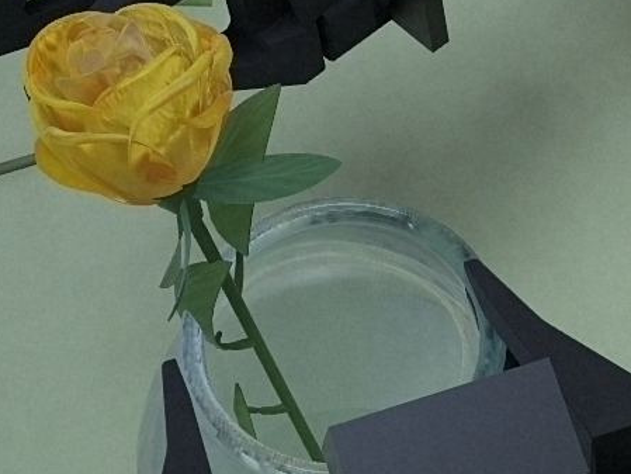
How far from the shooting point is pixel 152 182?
0.521 m

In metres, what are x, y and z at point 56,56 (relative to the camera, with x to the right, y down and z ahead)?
(-0.058, -0.040, 0.528)

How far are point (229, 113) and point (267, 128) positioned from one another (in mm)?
23

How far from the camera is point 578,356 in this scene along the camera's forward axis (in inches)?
20.35

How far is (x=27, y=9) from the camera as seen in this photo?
613 millimetres

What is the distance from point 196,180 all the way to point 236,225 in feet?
0.051

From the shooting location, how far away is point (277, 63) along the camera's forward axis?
2.021 ft

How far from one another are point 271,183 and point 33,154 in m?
0.301

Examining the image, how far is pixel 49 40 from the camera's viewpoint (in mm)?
526

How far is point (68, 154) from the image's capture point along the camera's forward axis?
0.528 metres

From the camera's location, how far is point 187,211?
0.535 m

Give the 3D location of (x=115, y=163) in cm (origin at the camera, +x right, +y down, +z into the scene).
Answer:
(-4.4, -1.6, 51.6)

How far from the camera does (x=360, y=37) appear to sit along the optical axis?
24.55 inches
